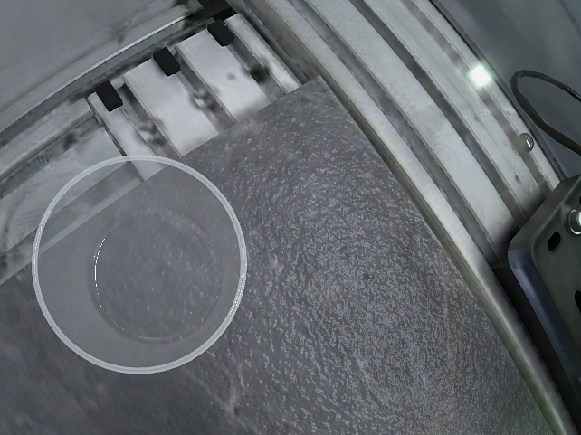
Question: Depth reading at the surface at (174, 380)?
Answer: 144mm

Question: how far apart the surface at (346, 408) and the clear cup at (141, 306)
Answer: 90mm

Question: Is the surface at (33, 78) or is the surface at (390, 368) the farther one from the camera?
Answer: The surface at (33, 78)

